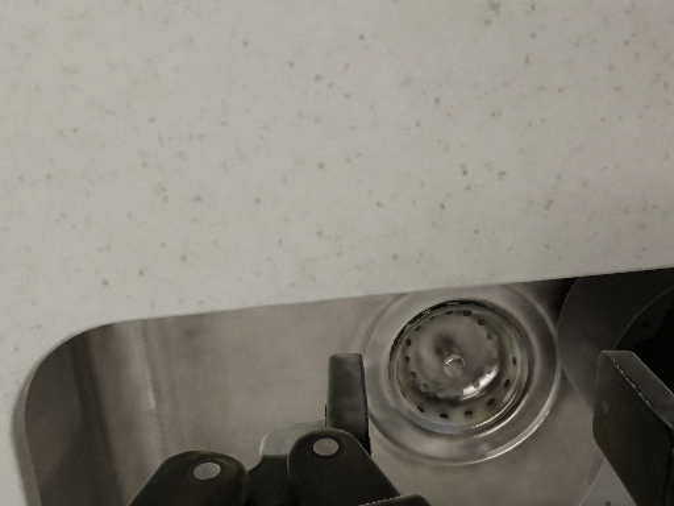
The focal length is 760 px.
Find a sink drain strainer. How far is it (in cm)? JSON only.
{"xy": [458, 343], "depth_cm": 46.2}
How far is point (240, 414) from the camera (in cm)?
42.9
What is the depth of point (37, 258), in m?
0.245
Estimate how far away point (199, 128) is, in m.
0.237
